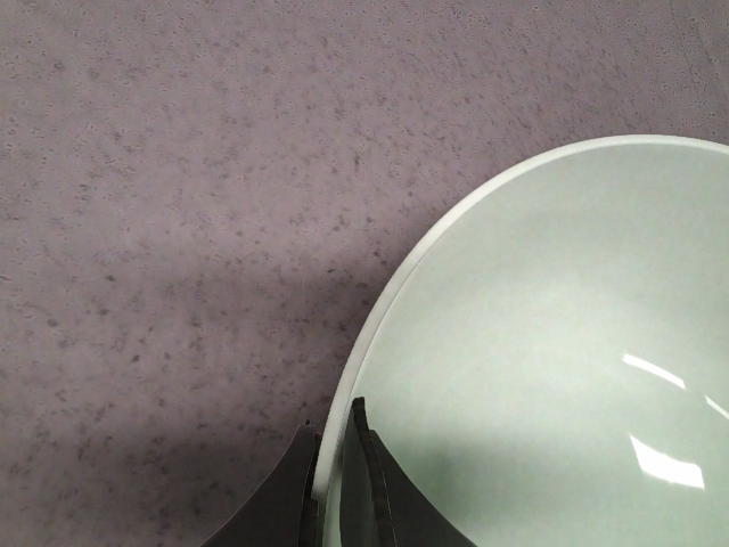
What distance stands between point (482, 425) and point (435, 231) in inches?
4.17

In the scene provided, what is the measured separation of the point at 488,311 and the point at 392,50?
15.3cm

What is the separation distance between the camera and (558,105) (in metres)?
0.27

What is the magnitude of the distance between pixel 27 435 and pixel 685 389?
0.23 metres

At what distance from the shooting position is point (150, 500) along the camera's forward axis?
16.0 centimetres

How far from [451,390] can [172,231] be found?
12.2 centimetres

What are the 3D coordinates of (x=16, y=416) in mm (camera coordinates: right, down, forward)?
(-112, 46, 159)

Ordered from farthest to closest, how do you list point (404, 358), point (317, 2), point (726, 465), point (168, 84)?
1. point (317, 2)
2. point (168, 84)
3. point (726, 465)
4. point (404, 358)

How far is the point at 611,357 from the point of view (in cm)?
19.0

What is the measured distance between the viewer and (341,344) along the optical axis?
0.634 ft

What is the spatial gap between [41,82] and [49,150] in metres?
0.03

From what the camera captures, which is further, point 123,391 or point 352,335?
point 352,335

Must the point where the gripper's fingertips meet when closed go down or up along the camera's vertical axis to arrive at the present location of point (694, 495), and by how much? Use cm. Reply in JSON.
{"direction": "down", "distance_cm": 3.8}

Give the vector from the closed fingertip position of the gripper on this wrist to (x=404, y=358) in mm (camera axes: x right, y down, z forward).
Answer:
(20, -17, 39)

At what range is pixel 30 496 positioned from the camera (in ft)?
0.50

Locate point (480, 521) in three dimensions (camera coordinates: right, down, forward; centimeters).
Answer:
(4.0, 8.6, 17.2)

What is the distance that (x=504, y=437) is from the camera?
0.599 feet

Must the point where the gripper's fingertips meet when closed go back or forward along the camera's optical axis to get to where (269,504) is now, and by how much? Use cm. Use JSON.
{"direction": "back", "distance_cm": 4.1}

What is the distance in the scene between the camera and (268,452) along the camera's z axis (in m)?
0.17

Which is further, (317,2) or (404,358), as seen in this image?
(317,2)

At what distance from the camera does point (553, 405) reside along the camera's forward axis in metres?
0.19

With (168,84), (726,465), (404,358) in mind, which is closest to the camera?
(404,358)

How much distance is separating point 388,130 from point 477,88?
0.200ft

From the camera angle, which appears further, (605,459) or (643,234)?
(605,459)

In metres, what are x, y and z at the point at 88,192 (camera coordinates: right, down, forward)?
(-0.106, -0.031, 0.189)

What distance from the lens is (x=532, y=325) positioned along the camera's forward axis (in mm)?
184

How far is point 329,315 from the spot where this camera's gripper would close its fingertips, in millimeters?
84
